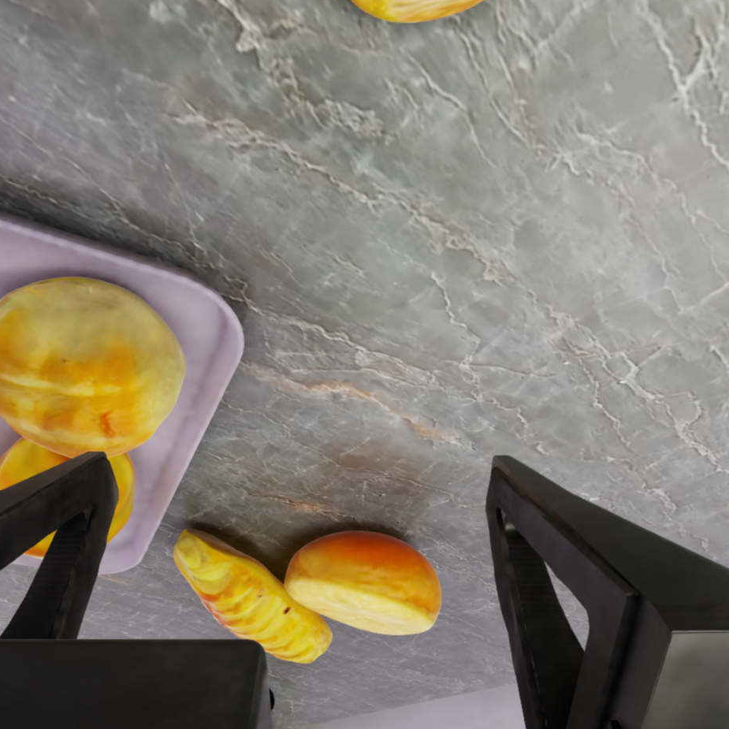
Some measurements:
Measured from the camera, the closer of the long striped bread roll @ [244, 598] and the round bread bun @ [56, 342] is the round bread bun.
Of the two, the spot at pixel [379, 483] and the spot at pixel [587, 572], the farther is the spot at pixel [379, 483].
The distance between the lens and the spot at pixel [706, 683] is 8 centimetres.
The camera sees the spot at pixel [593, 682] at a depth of 9 centimetres.
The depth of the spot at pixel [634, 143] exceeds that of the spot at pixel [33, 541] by 11 centimetres.
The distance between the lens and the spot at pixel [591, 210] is 24 centimetres.
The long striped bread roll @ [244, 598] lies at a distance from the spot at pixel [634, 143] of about 31 centimetres.
